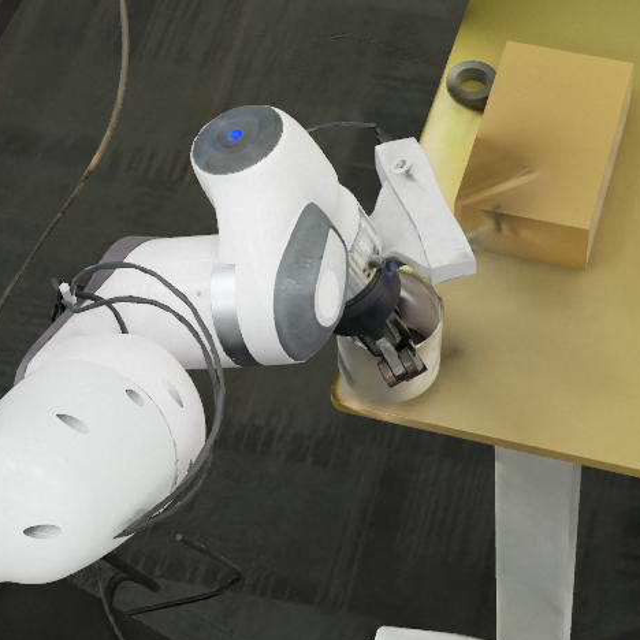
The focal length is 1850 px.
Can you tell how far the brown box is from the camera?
1.74 m

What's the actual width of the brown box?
0.13 m

